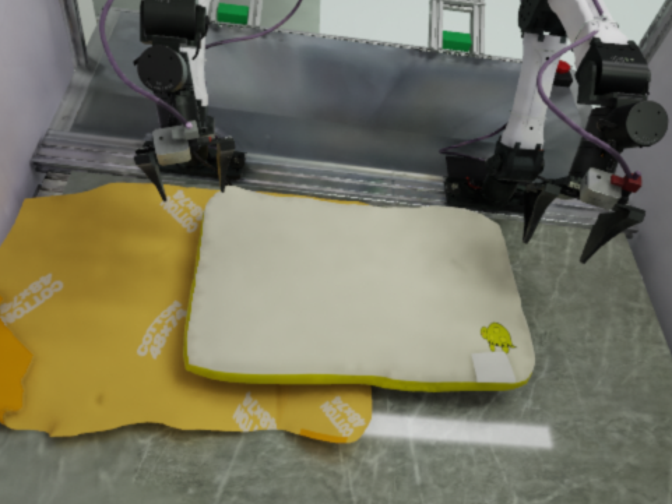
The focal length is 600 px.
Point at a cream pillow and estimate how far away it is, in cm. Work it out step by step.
Position in the image: (275, 321)
Edge pixels: (192, 280), (522, 311)
Size in pixels = √((522 - 192)² + (311 - 280)²) = 331 px
Actual size ≈ 52.0 cm
Depth = focal length · actual size / size in pixels = 600 · 52.0 / 331 = 94.3 cm
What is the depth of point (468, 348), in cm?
90.1
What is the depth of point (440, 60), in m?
1.51
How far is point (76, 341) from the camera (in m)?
0.93
